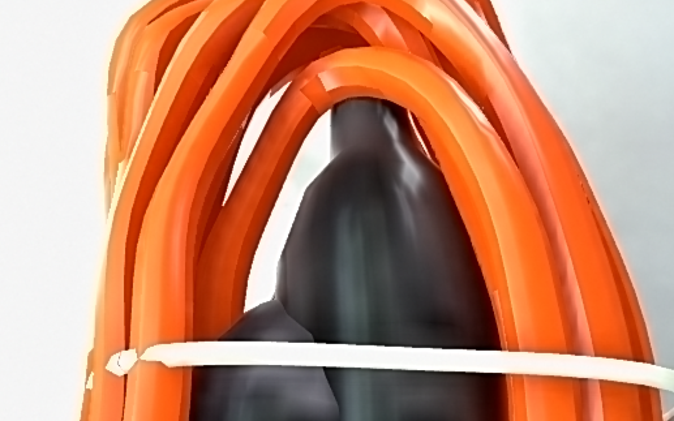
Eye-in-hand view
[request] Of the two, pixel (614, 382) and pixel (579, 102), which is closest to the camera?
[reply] Pixel (614, 382)
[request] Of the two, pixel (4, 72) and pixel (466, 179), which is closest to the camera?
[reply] Pixel (466, 179)
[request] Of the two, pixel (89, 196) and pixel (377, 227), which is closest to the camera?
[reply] Pixel (377, 227)
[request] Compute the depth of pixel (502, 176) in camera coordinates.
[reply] About 92 mm
